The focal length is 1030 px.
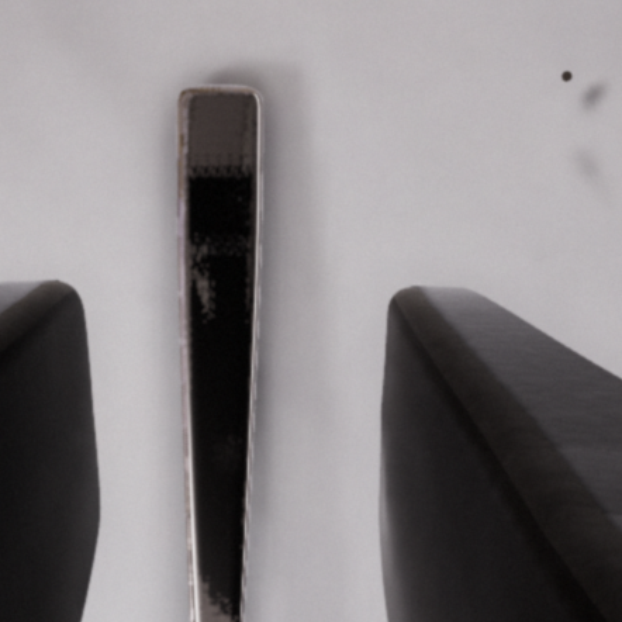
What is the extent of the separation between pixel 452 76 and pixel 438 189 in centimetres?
1.3

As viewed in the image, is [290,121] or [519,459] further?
[290,121]

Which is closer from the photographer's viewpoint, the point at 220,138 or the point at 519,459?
the point at 519,459

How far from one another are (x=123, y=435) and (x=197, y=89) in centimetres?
4.1

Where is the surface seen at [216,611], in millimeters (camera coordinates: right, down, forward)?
(-11, 34, 118)

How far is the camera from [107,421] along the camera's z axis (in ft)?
0.40

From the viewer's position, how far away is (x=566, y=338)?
0.402 ft

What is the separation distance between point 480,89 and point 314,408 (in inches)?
1.64

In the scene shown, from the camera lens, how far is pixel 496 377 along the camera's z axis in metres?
0.05

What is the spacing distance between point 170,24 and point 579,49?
4.7 cm

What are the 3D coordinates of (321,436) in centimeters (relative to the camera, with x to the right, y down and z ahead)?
(0.1, 1.5, 12.3)

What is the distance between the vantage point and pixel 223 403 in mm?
117

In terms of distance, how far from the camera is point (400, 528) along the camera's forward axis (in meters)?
0.07

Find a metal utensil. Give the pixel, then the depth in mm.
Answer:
[223,189], 116 mm

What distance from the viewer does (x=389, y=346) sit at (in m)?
0.07

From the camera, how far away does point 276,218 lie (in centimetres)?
12.1

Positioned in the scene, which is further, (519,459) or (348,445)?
(348,445)

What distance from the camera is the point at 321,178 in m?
0.12
